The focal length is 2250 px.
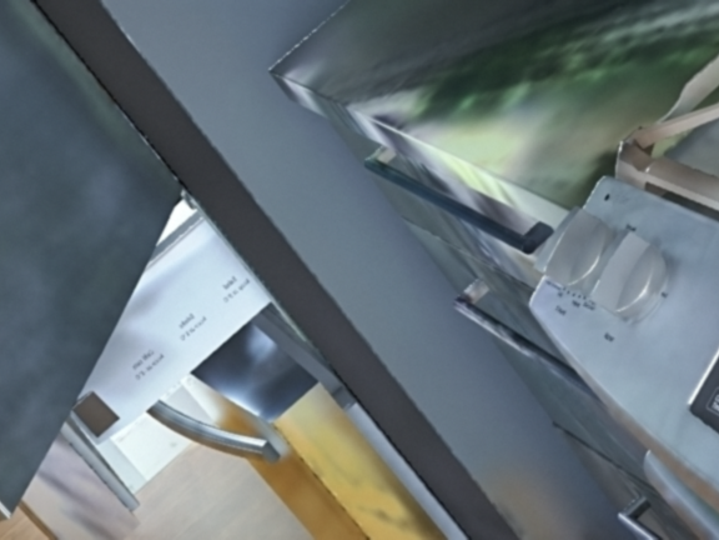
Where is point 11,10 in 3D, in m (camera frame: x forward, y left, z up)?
(2.101, 0.325, 0.242)

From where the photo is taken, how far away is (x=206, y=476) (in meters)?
3.642

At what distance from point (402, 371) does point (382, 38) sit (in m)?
0.409

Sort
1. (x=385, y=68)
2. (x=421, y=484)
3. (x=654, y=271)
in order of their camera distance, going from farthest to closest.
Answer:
(x=421, y=484)
(x=385, y=68)
(x=654, y=271)

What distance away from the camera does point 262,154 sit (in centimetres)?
223.7

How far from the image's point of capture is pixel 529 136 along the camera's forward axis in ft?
5.807

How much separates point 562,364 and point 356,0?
46.6cm

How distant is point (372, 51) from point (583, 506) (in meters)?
0.649

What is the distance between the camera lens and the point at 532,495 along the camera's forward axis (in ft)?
8.048

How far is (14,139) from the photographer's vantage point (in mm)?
2043

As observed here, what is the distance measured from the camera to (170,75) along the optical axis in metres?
2.180

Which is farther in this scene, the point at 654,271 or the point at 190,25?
the point at 190,25

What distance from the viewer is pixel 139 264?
2132 mm

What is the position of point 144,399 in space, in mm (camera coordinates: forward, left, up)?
(2335, 223, -134)

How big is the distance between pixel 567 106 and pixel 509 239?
0.121 m

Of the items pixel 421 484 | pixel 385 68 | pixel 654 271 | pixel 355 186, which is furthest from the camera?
pixel 421 484

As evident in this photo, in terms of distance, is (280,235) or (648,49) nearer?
(648,49)

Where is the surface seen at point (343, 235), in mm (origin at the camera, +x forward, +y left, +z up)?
(2292, 16, 35)

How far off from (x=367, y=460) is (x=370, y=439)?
70 millimetres

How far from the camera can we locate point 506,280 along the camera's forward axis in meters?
2.097

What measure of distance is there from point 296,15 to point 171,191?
212mm

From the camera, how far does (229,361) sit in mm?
2511

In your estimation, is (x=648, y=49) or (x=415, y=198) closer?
(x=648, y=49)
